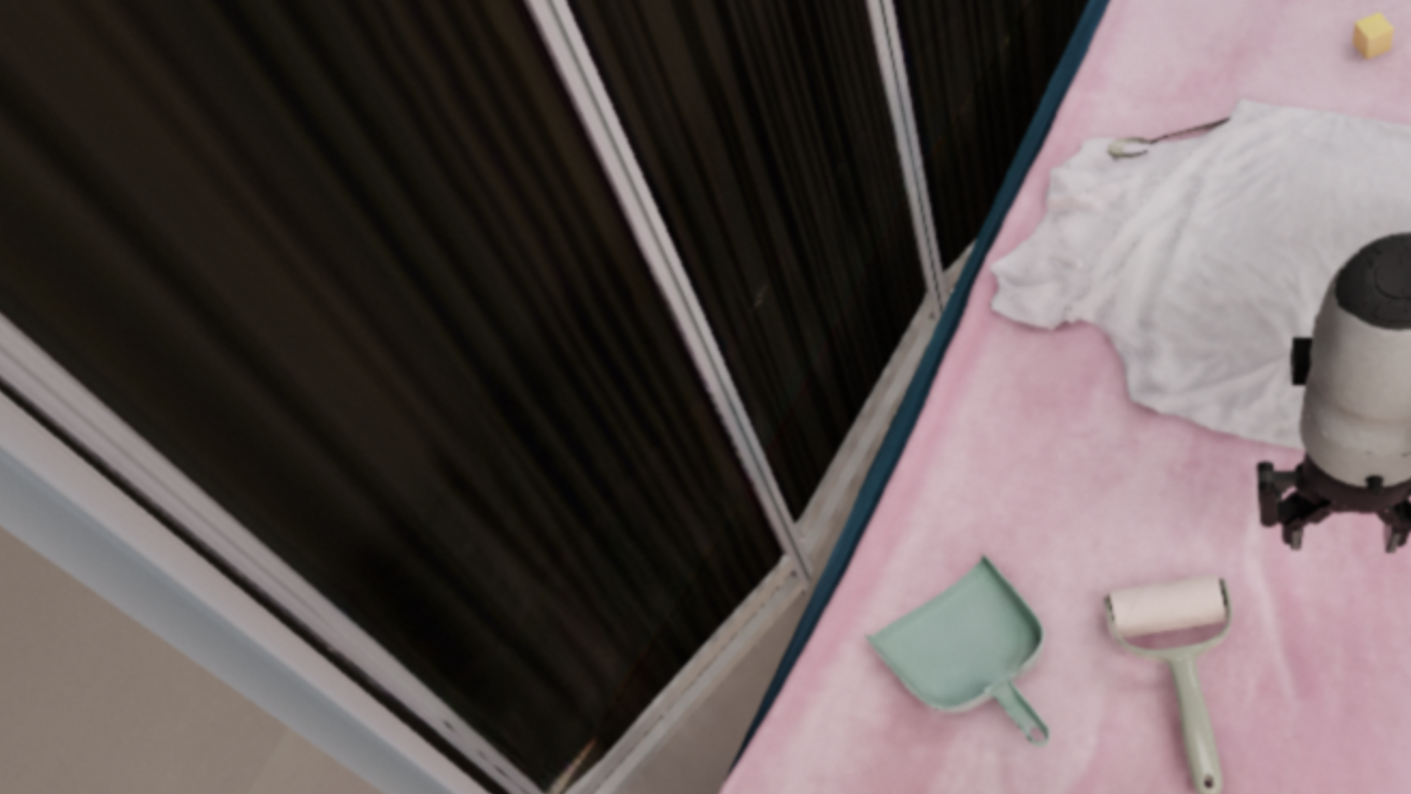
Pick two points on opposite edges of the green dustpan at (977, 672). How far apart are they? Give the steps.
Real size ~ 13.0 cm
Opposite edges: (932, 707), (1043, 624)
Size in the image = sqrt((1043 - 932)**2 + (707 - 624)**2) = 139 px
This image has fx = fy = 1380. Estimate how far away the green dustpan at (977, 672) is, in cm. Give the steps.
Depth = focal length * real size / size in the image = 1380 * 13.0 / 139 = 129.1 cm
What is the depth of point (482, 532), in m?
1.509
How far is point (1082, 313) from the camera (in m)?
1.493
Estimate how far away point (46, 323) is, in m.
1.024
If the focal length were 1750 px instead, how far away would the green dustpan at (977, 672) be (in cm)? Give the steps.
Depth = focal length * real size / size in the image = 1750 * 13.0 / 139 = 163.7 cm
